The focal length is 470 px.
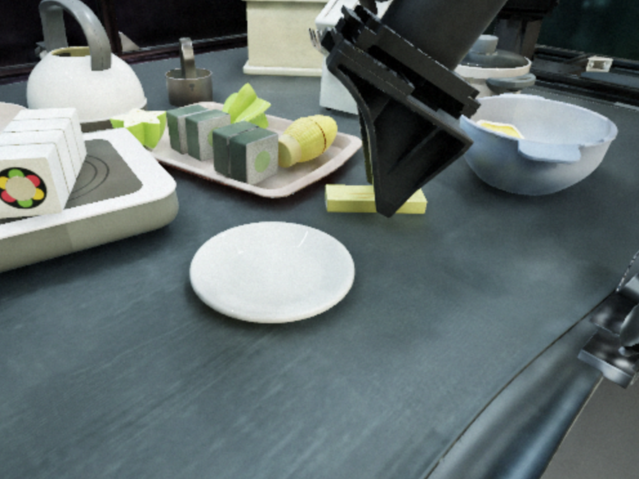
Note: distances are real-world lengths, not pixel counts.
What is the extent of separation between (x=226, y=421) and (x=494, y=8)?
0.26m

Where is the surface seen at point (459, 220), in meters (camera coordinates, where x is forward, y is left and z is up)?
(0.361, -0.105, 0.014)

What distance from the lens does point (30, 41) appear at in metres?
0.64

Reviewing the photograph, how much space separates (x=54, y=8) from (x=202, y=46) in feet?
1.16

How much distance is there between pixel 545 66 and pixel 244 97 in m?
0.49

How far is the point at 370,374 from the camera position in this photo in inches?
9.15

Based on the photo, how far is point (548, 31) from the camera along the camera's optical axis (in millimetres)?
925

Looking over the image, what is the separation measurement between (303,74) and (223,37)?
0.797ft

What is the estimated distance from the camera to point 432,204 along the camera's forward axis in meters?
0.38

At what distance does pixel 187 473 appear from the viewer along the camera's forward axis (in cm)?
18.5

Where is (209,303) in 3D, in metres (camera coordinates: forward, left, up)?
(0.253, 0.060, -0.035)

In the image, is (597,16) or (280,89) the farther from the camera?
(597,16)

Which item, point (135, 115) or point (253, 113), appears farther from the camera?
point (253, 113)

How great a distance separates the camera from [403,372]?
0.23 metres

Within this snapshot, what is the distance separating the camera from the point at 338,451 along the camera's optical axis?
0.20 meters

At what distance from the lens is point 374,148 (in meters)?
0.30

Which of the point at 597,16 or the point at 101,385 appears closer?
the point at 101,385
